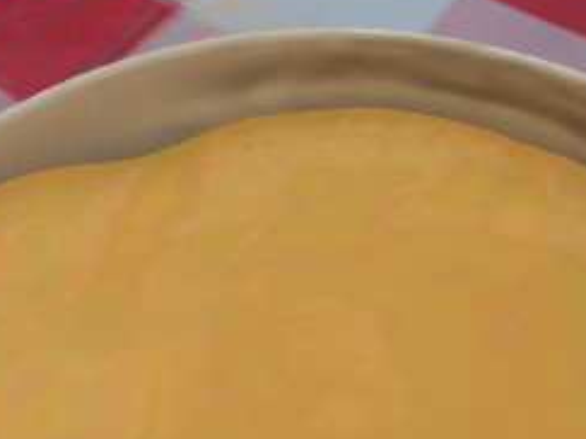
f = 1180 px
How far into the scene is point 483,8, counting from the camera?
9.7 inches from the camera.
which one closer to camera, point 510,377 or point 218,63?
Point 510,377.
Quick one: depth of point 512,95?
Estimated at 6.0 inches.
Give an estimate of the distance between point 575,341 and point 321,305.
That's roughly 1.1 inches.
